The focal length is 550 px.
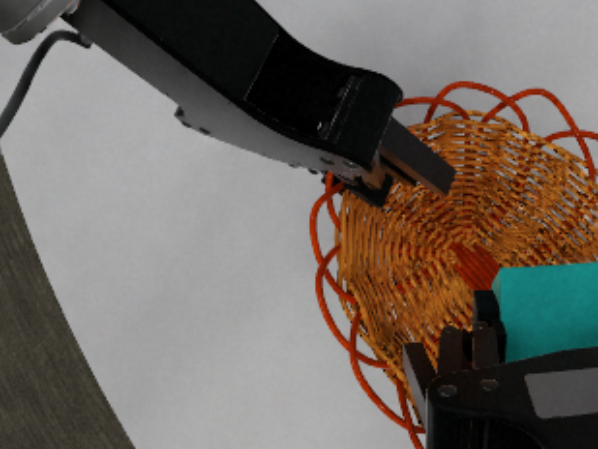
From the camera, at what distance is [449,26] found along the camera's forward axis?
0.323 m

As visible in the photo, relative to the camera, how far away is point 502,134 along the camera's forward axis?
0.208m

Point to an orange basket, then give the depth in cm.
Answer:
(475, 264), 21.9 cm

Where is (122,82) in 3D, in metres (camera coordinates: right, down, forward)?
(-0.135, -0.101, 0.391)

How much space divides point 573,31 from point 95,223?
0.344 metres

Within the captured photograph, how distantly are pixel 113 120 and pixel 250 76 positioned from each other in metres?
0.278

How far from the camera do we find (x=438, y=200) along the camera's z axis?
0.748 ft

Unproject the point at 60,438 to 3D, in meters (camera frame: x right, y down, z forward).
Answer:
(-0.569, 0.531, 1.182)

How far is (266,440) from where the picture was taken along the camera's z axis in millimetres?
306

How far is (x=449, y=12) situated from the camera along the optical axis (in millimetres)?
325

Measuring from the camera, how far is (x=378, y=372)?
11.62 inches

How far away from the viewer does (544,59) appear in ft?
0.985

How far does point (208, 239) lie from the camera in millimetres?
342

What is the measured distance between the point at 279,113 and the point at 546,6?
240 millimetres
